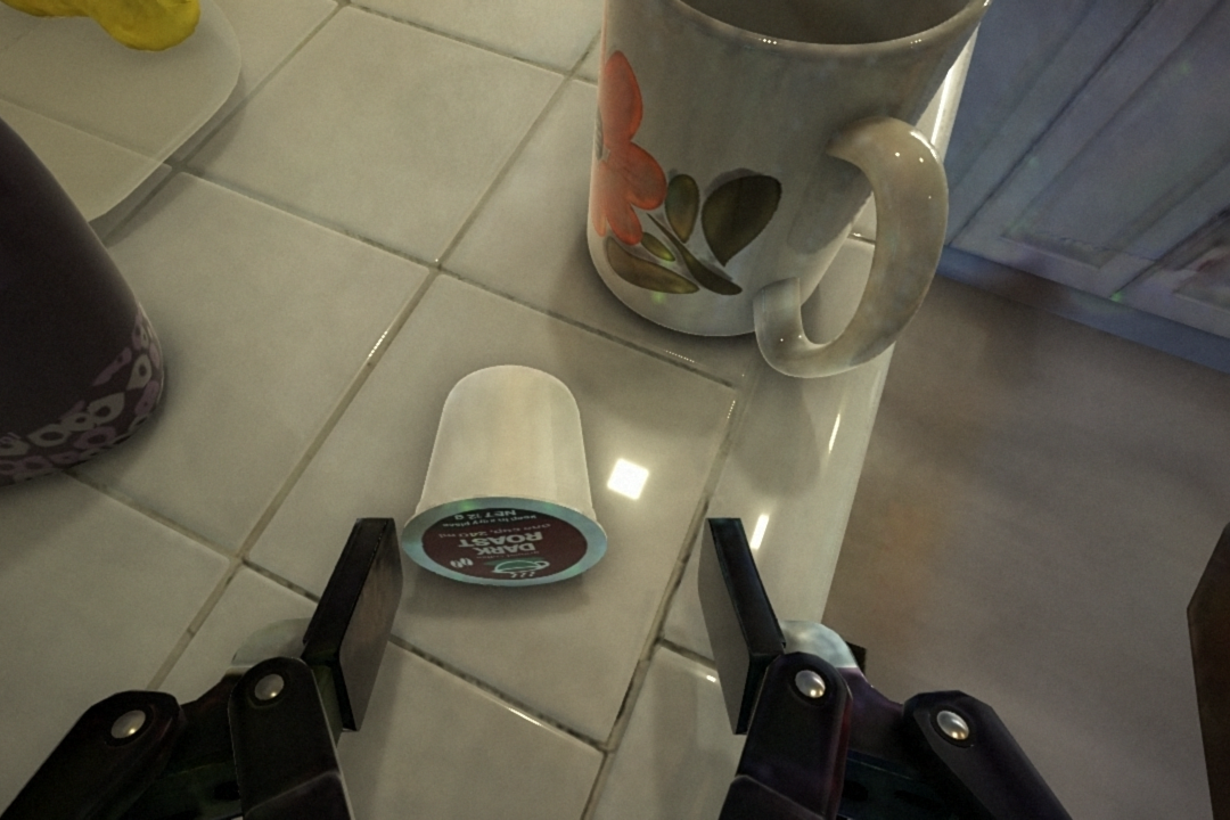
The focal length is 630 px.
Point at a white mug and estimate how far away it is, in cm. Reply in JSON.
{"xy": [754, 224], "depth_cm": 15.9}
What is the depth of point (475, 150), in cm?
24.5
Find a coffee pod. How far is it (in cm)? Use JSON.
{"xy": [483, 517], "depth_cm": 14.1}
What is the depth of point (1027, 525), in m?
1.125
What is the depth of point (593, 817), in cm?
15.1
